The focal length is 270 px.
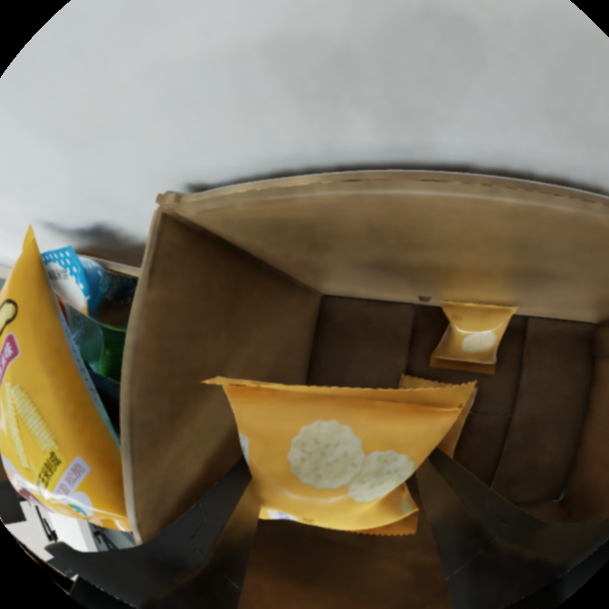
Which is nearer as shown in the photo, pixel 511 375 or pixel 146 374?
pixel 146 374

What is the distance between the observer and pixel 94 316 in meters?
0.156

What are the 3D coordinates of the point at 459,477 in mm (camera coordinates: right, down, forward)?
(46, 53, 60)

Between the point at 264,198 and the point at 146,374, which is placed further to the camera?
the point at 146,374

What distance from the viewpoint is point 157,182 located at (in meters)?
0.087

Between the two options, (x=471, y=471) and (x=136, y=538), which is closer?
(x=136, y=538)

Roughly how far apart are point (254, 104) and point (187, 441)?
5.27 inches

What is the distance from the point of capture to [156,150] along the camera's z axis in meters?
0.066

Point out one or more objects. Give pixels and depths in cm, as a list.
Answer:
- large chips bag (71, 465): 9.1 cm

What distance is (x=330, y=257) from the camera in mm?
109

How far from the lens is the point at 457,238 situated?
6.5cm

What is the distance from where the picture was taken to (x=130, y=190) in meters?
0.094

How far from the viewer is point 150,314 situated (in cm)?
8.9

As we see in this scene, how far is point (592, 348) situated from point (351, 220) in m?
0.247

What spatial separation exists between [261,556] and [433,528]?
10.0 centimetres

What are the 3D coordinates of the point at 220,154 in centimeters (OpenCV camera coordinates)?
(-2.6, -4.4, 6.8)

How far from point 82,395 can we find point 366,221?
0.190 meters

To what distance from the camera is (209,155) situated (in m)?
0.069
